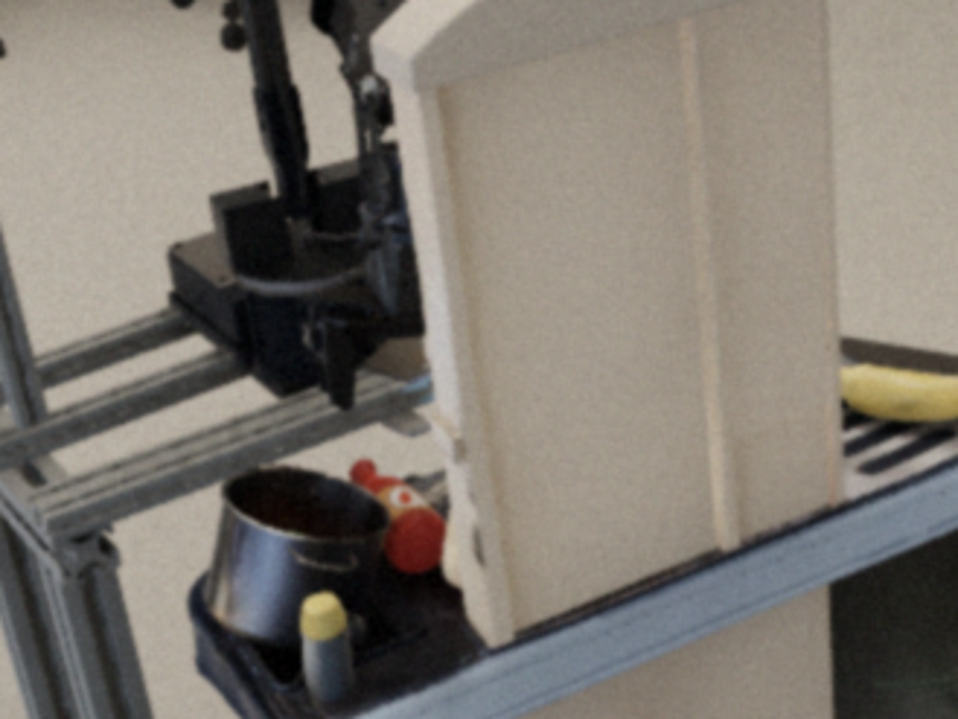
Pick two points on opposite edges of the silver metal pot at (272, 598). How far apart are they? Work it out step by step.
True size ≈ 8.8 cm
Edges: (215, 540), (375, 576)
Size in the image = √((375 − 215)² + (576 − 540)²) = 164 px
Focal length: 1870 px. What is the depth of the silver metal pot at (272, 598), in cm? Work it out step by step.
Depth = focal length × true size / size in the image = 1870 × 8.8 / 164 = 100.3 cm
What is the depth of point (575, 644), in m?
0.999
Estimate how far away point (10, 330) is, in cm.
120.8
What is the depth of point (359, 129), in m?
0.968
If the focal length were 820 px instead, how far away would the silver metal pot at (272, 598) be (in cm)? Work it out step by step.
Depth = focal length × true size / size in the image = 820 × 8.8 / 164 = 44.0 cm
